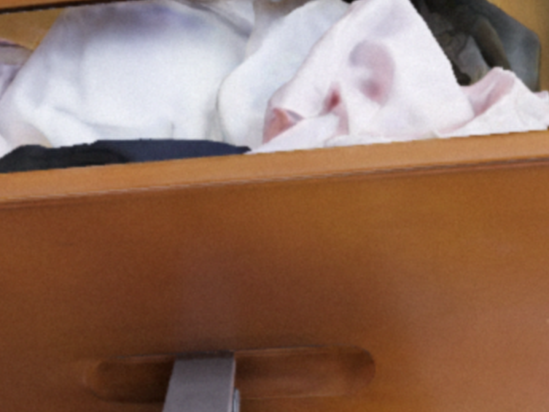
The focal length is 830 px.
What distance is the spot at [271, 363] from the camera at (centimetres)? Number only. -> 31.2
Estimate depth: the spot at [46, 116]. I need it in centimetres. Number only. -> 41.5
How far apart, point to point, are the spot at [233, 360] and the spot at [121, 11] (centimetres)? Number only. -> 21.8
From where this photo was taken, how far away is the spot at [121, 11] (centimetres)? Number only. -> 43.1
Can you tell how far the spot at [156, 3] is from the camera (centimetres)? Number only. -> 43.4
I'm wondering how far the spot at [156, 3] is from the spot at [271, 363]. I need it in centimetres. Number only. -> 21.5
Ranking the spot at [274, 115] and the spot at [233, 360] by distance from the camera, which comes out farther? -> spot at [274, 115]
